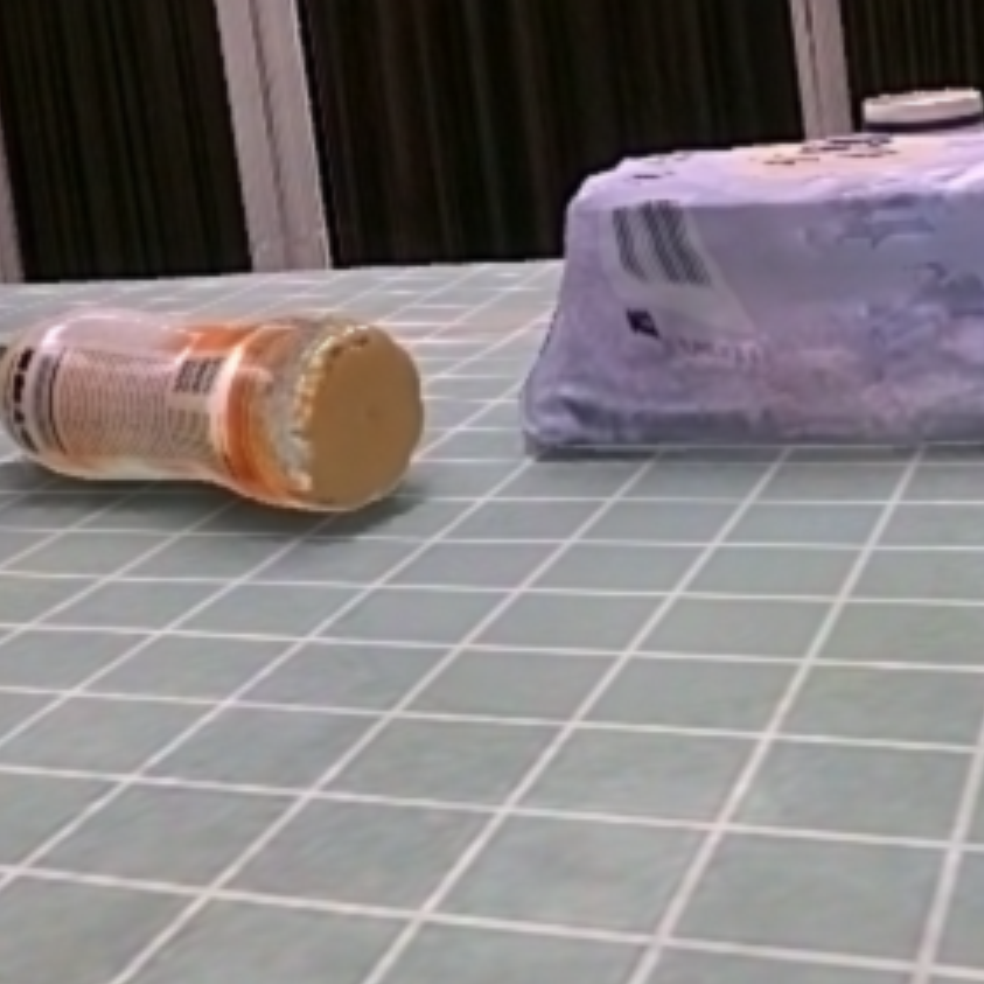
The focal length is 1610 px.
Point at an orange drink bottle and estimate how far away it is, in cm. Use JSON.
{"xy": [274, 376], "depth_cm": 52.3}
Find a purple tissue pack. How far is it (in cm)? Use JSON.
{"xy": [842, 313], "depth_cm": 55.8}
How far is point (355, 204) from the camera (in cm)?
126.8
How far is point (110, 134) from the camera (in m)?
1.405
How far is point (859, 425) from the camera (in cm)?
55.6
